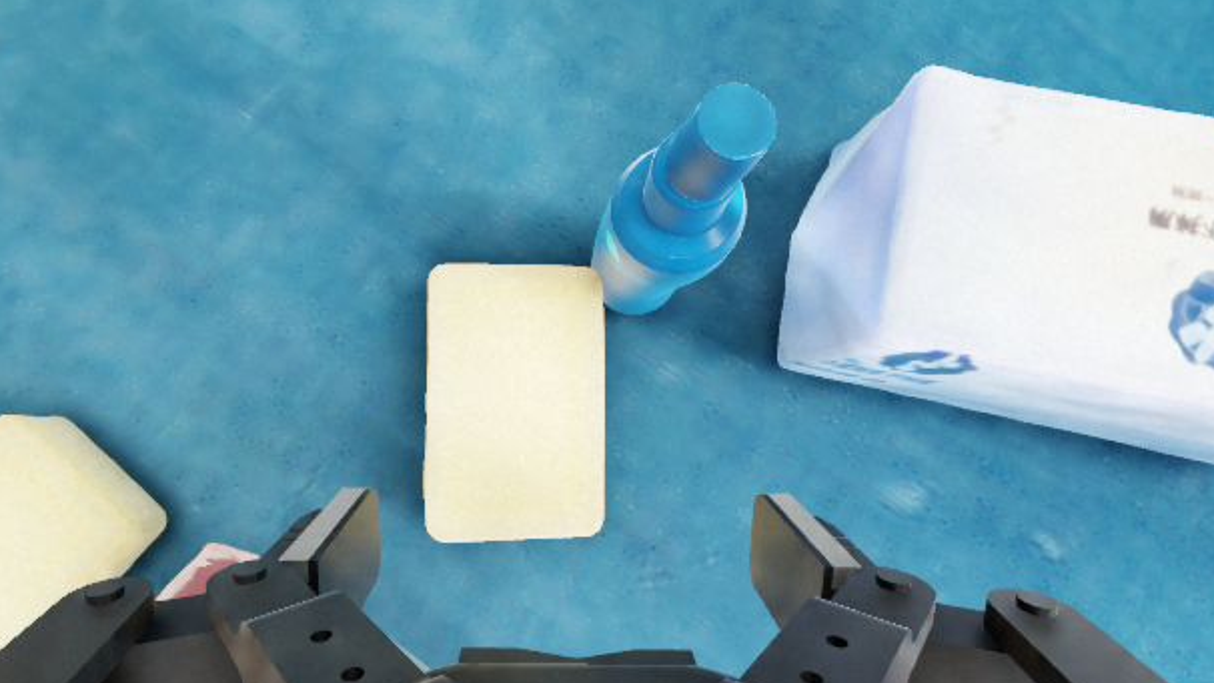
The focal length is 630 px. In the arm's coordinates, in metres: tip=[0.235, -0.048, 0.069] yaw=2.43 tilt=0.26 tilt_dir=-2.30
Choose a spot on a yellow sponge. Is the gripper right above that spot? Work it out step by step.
Yellow sponge: at (511, 463)
Spot straight below the gripper: (558, 482)
Offset right in the picture ≈ -0.019 m
Offset up in the picture ≈ 0.008 m
Picture right, in the arm's axes = (cos(yaw), sin(yaw)) = (cos(2.43), sin(2.43)) = (-0.757, 0.653)
Picture up, in the arm's axes = (-sin(yaw), cos(yaw)) = (-0.653, -0.757)
Move = offset right * picture right + offset up * picture up = -0.019 * (-0.757, 0.653) + 0.008 * (-0.653, -0.757) = (0.009, -0.018) m
New position = tip + move = (0.235, -0.048) + (0.009, -0.018) = (0.244, -0.066) m
Distance to move = sqrt(0.009^2 + (-0.018)^2) = 0.02012 m
Lined up (within 0.02 m)? 0.02012 >= 0.02, so no
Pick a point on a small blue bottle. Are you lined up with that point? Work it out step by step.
Small blue bottle: at (664, 241)
Spot straight below the gripper: (558, 482)
Offset right in the picture ≈ 0.028 m
Offset up in the picture ≈ 0.076 m
Picture right, in the arm's axes = (cos(yaw), sin(yaw)) = (cos(2.43), sin(2.43)) = (-0.757, 0.653)
Picture up, in the arm's axes = (-sin(yaw), cos(yaw)) = (-0.653, -0.757)
Move = offset right * picture right + offset up * picture up = 0.028 * (-0.757, 0.653) + 0.076 * (-0.653, -0.757) = (-0.071, -0.039) m
New position = tip + move = (0.235, -0.048) + (-0.071, -0.039) = (0.164, -0.087) m
Distance to move = sqrt((-0.071)^2 + (-0.039)^2) = 0.081 m
Lined up (within 0.02 m)? 0.081 >= 0.02, so no
